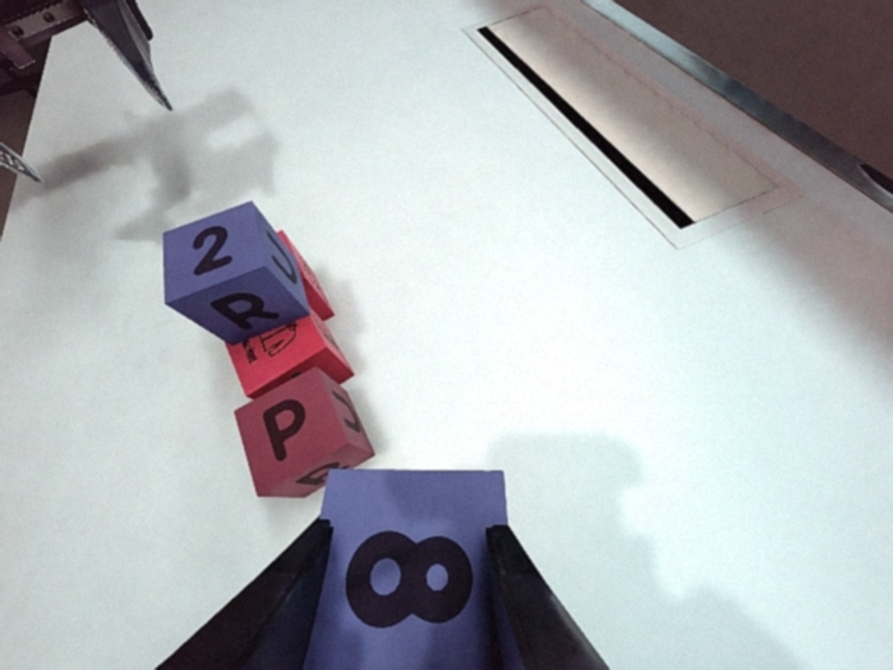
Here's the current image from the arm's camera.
(1) What's the fingertip-to-target distance if the target is the red block seen at (x=289, y=426) in m? A rough figure will do. Tell me briefly.
Solution: It measures 0.11 m.
(2) Tell me the gap between the fingertips and the purple block seen at (x=218, y=264). Report lengths in m. A rough figure will do. Tell me briefly.
Solution: Approximately 0.15 m.
(3) To get my fingers lined up with the flat rectangular panel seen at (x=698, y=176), which way and how far do I move sideways in m? A rough figure will do. Reply in plain English.
Solution: 0.22 m right to line up with the flat rectangular panel.
(4) Suppose you drive the end effector forward by 0.4 m. Would you still come up short of the flat rectangular panel? True or false?
Solution: false
(5) image from the wrist: is it up or down to get on the flat rectangular panel
Tell me briefly.
Solution: Looks like up.
